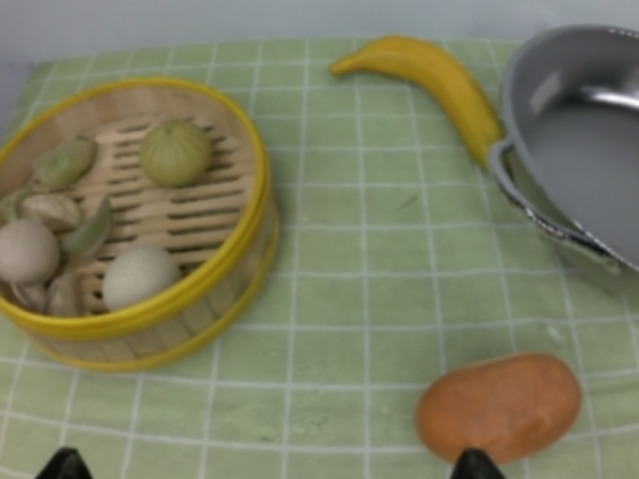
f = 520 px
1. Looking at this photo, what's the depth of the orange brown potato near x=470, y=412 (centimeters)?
24.0
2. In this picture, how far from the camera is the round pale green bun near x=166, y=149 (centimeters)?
33.3
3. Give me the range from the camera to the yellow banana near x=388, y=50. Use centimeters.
44.0
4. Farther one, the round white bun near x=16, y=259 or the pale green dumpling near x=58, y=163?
pale green dumpling
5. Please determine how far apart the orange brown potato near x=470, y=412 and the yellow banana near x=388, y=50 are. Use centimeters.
32.5
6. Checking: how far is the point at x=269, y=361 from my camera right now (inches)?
12.4
